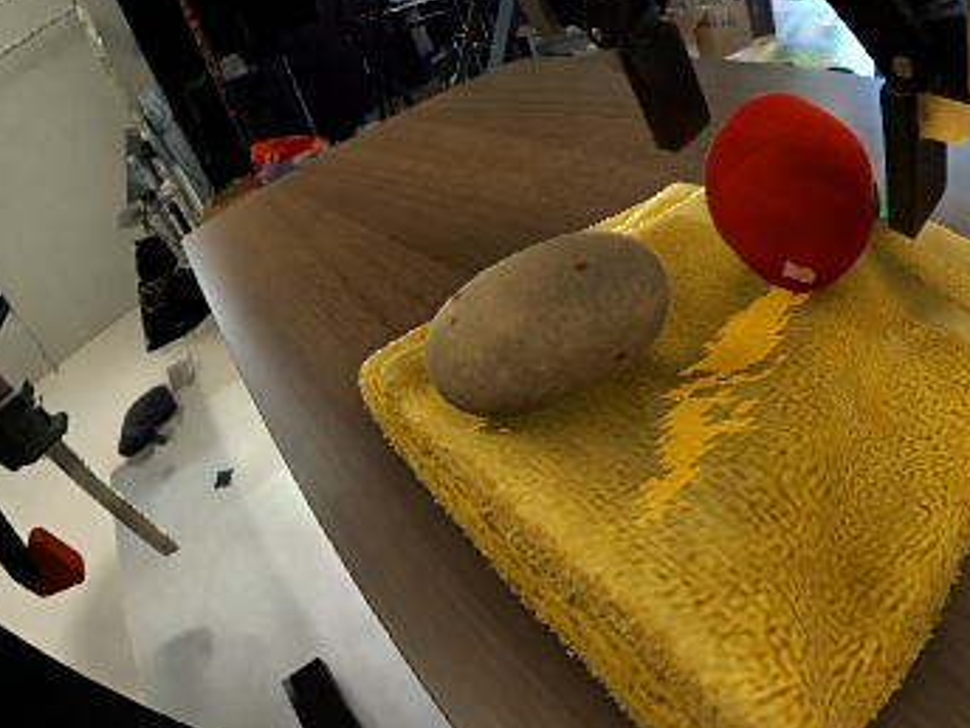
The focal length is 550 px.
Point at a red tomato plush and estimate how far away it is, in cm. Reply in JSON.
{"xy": [807, 167], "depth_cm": 10.6}
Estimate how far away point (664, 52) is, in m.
0.137
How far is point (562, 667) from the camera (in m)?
0.104
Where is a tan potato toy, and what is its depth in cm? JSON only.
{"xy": [517, 314], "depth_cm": 11.2}
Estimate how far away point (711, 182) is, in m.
0.130
